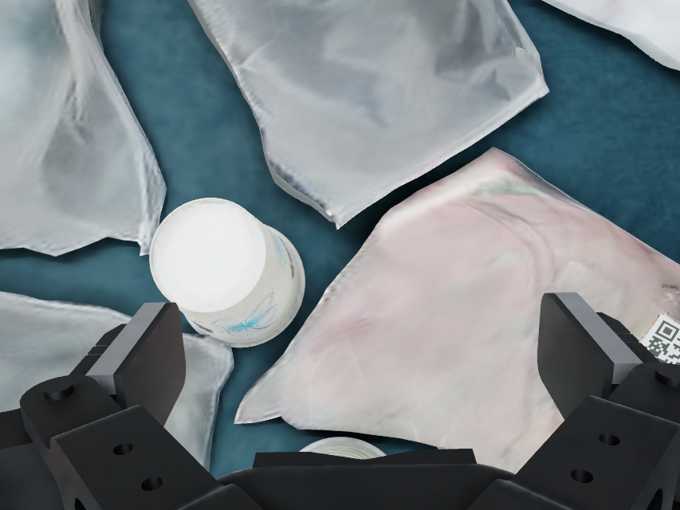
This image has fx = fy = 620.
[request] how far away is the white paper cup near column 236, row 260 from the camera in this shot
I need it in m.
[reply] Maybe 0.278 m.
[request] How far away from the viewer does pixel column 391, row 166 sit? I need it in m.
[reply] 0.324 m or so.
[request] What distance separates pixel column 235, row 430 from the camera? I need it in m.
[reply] The camera is 0.338 m from pixel column 235, row 430.
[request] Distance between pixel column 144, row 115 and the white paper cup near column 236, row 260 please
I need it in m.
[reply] Close to 0.152 m.
